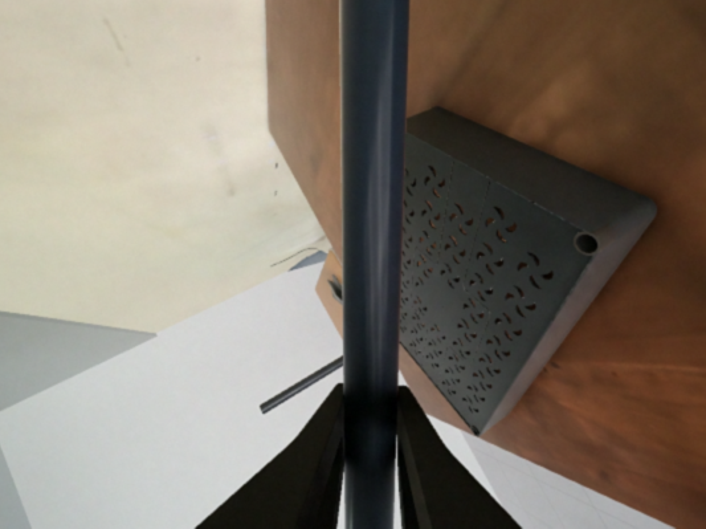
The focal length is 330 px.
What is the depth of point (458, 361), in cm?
43.2
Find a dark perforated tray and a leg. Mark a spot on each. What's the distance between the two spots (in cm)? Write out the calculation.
Dark perforated tray: pixel (554, 199), depth ≈ 22.6 cm
Leg: pixel (380, 96), depth ≈ 7.2 cm
Offset across the image ≈ 13.1 cm
Depth offset = 22.6 - 7.2 = 15.4 cm
Distance = √(offset across the image² + depth offset²) = √(13.1² + 15.4²) = 20.2 cm
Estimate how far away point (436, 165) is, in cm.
30.2
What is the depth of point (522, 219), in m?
0.245
